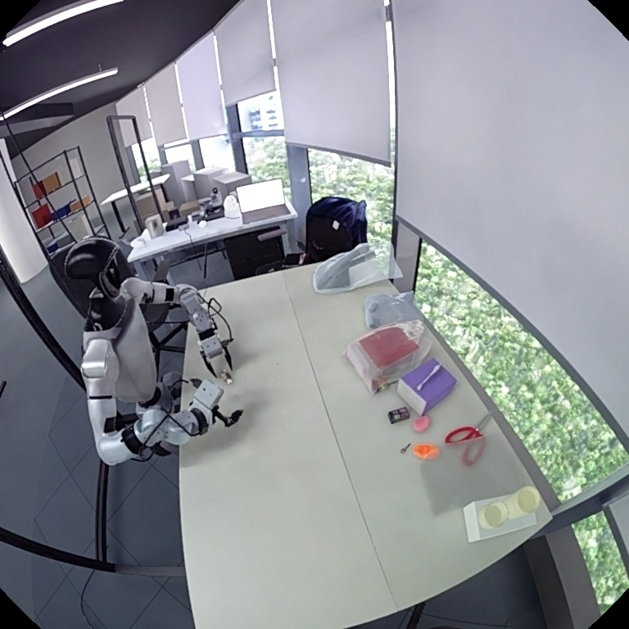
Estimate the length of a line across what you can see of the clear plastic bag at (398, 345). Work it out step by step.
True size ≈ 21.8 cm
Opposite edges: (355, 371), (422, 332)
Size in the image = √((422 - 355)² + (371 - 332)²) = 78 px
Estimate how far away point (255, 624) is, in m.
0.32
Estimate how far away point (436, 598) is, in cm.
71.0
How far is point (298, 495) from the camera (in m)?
0.54
